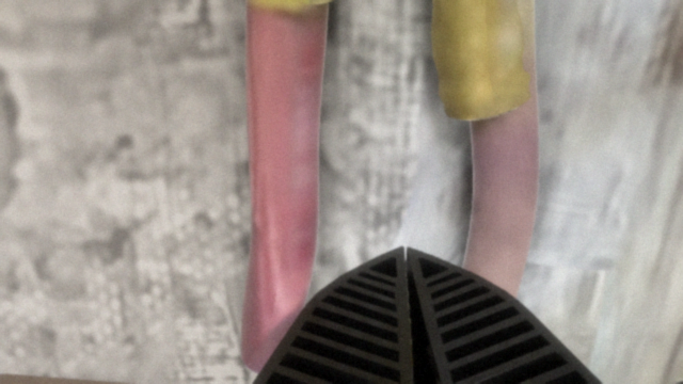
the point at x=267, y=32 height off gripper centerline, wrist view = up: 4.4 centimeters
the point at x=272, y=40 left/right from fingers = left: 2.3 centimeters
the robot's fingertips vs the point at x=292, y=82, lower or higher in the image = lower
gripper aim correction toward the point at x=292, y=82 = left: 1.9 centimeters and up: 3.6 centimeters
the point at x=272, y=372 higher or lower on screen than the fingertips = lower
